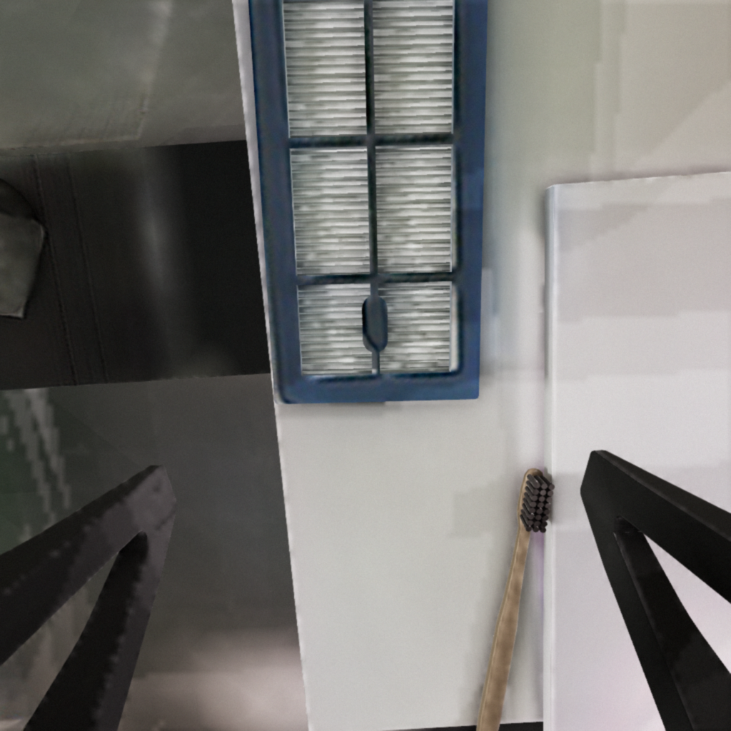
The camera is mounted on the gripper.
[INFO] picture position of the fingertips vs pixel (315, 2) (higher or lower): lower
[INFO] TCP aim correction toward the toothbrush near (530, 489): right: 2.9 in, down: 3.0 in
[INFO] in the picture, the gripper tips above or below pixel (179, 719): above
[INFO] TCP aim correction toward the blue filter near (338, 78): left: 0.4 in, up: 3.3 in
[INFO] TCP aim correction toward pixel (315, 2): left: 0.8 in, up: 4.2 in
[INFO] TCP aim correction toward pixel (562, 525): right: 3.6 in, down: 3.7 in
